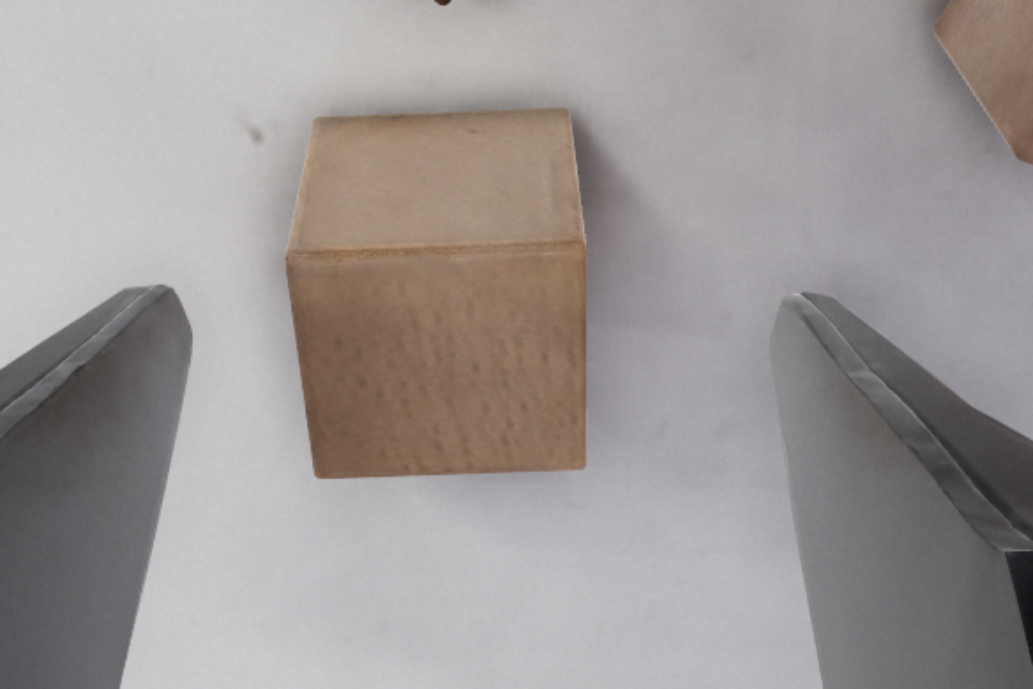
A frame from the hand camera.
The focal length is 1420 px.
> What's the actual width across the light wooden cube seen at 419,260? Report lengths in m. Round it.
0.03 metres.
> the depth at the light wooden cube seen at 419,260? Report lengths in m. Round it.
0.14 metres.
